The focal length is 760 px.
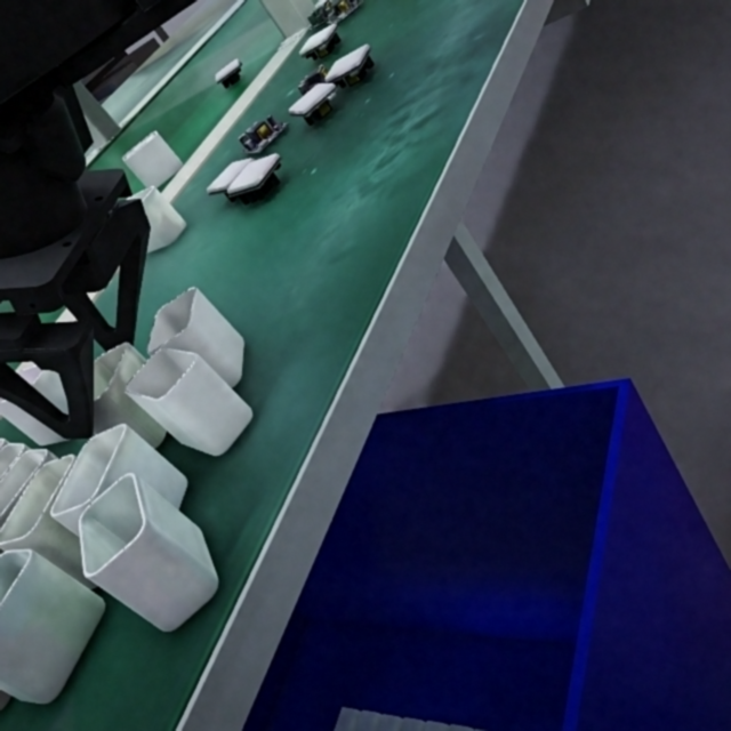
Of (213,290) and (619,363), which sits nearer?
(213,290)

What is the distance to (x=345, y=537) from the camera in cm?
75.9

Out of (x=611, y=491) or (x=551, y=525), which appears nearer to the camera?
(x=611, y=491)

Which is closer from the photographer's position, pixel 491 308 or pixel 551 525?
pixel 551 525

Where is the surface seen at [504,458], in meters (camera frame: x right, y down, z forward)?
(0.104, 0.070, 0.567)

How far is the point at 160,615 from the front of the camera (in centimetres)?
27.9

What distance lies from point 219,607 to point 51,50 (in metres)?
0.206

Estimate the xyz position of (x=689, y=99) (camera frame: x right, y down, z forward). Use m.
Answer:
(0.788, -0.646, 1.841)

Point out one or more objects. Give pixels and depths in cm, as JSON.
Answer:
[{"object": "white square block", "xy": [252, 177], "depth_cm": 56.6}, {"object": "white plastic container", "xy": [160, 385], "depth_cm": 37.5}]

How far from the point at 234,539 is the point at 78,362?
10.0 cm

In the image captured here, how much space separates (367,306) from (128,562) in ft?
0.558

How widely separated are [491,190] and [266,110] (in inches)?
55.39

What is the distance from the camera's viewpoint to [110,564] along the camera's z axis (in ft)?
0.865

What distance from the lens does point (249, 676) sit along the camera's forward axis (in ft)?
0.904

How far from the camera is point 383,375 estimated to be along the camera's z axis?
0.362 metres

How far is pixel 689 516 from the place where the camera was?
521 millimetres

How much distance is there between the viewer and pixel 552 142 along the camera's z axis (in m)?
2.083

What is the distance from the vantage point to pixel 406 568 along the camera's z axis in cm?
76.4
